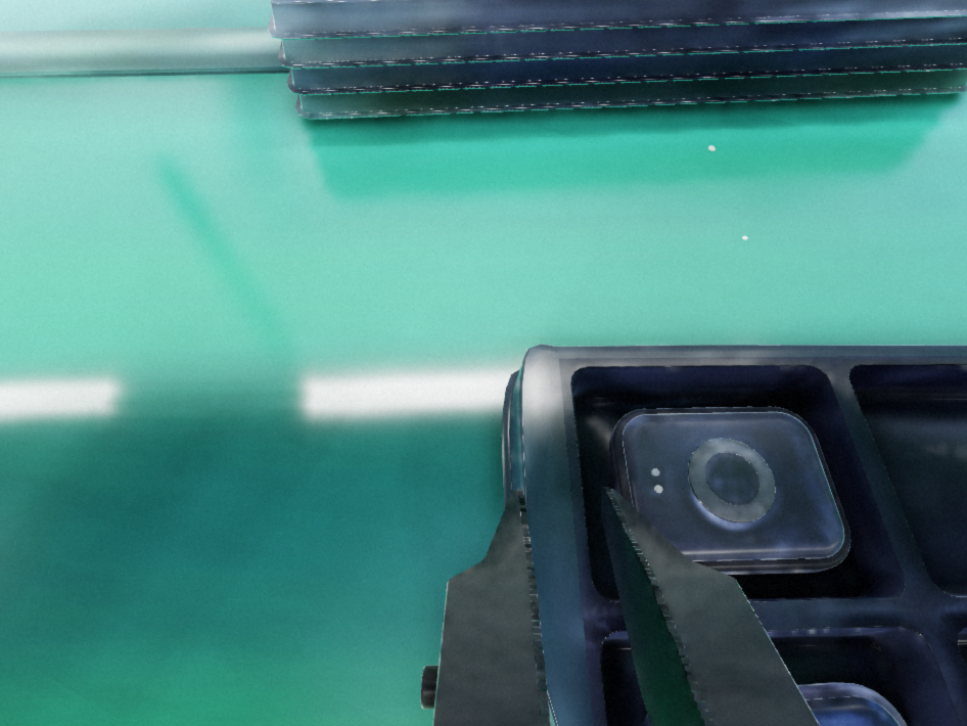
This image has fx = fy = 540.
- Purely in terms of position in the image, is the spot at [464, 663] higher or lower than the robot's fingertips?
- lower
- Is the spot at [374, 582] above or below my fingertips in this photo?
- below
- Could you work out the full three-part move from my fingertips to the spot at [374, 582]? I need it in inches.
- left 1.7 inches, down 1.2 inches and forward 0.3 inches
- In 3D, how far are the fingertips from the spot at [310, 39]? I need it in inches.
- 7.0 inches
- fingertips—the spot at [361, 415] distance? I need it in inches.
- 2.6 inches
